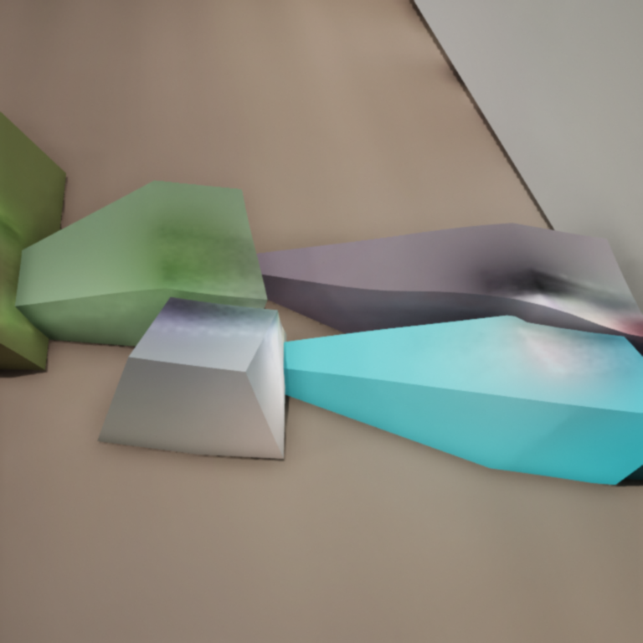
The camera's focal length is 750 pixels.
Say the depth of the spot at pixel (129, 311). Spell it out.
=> Twenty-three centimetres
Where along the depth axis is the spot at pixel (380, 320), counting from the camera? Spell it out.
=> Twenty-five centimetres
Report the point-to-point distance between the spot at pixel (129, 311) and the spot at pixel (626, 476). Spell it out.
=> Sixteen centimetres
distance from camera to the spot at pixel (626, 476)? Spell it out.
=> Twenty-two centimetres
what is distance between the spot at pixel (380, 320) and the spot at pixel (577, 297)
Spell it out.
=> Six centimetres
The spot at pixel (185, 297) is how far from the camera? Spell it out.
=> Twenty-three centimetres
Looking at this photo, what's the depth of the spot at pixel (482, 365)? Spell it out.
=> Twenty-one centimetres
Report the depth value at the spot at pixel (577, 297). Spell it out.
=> Twenty-two centimetres
